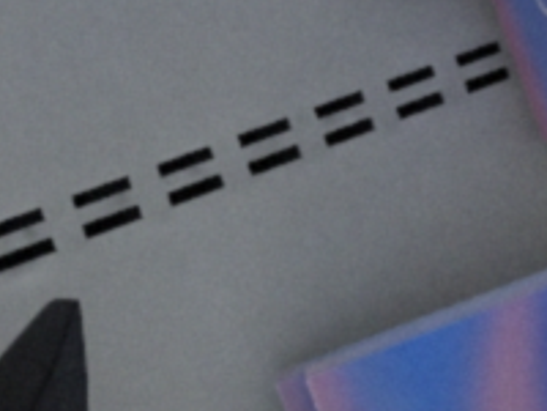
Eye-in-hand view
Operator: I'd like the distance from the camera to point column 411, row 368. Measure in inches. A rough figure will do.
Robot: 12in
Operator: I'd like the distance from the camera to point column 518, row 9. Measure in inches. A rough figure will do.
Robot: 15in
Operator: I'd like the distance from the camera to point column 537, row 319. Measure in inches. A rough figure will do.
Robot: 12in
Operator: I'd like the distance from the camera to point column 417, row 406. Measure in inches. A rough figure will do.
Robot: 12in
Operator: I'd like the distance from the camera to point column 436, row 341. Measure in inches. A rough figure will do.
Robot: 12in
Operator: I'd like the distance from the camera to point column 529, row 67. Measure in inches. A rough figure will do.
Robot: 15in
